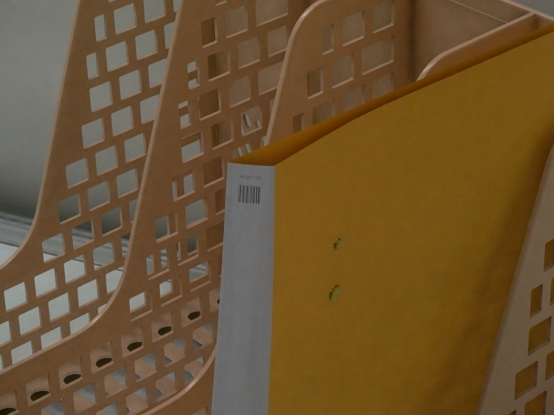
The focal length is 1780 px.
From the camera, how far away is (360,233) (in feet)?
2.276

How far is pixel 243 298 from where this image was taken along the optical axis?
66.1 cm

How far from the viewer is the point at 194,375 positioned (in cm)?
103.8

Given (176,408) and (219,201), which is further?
(219,201)

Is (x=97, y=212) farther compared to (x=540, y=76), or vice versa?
(x=97, y=212)

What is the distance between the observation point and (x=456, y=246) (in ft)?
2.457

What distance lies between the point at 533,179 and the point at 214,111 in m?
0.335

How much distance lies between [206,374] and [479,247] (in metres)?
0.192

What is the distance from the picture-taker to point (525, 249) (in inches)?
29.70

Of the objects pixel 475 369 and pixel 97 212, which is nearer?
pixel 475 369

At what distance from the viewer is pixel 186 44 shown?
0.912 meters

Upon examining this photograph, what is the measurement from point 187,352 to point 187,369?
0.146 ft

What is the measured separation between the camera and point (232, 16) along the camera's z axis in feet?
3.330

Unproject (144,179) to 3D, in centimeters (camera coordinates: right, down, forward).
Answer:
(-6.9, -1.4, 92.8)

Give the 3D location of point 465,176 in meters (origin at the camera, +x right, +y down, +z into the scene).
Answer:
(0.077, -0.013, 0.726)

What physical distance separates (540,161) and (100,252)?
49.9 centimetres

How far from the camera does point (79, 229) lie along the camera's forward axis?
4.019ft

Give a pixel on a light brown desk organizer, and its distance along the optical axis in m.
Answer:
[365,45], 0.883 m
